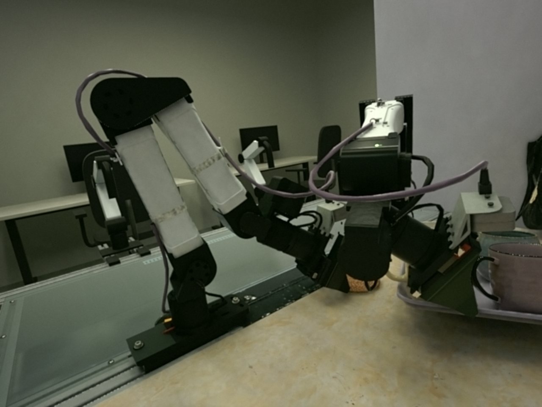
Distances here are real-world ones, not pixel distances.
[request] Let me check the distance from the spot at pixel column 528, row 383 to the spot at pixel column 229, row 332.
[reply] 414 millimetres
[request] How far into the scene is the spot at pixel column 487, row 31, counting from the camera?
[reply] 854 millimetres
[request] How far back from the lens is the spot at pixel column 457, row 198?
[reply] 1015 millimetres
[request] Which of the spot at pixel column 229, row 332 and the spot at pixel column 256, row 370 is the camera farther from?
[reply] the spot at pixel column 229, row 332
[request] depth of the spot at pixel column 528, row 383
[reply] 365 millimetres
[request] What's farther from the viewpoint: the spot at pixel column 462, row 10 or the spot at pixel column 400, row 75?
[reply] the spot at pixel column 400, row 75
